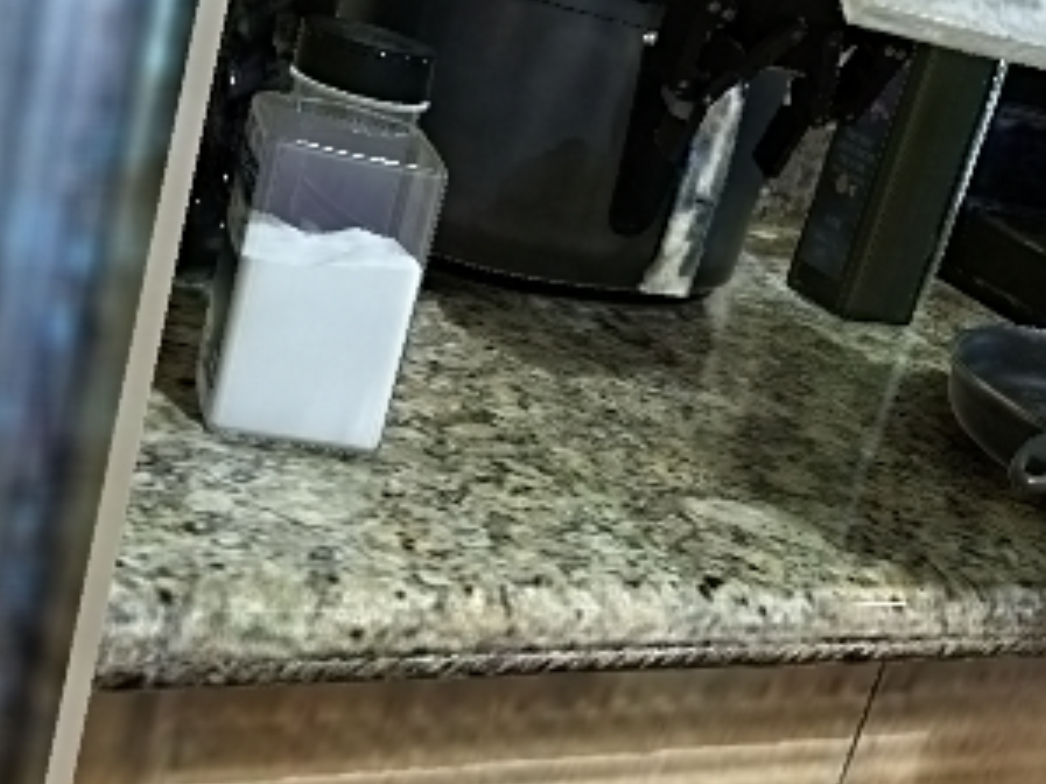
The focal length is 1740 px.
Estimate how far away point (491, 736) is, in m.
0.722
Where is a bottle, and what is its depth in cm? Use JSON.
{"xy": [313, 197], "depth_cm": 67.8}
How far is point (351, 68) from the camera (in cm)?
67.4
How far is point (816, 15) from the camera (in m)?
0.877
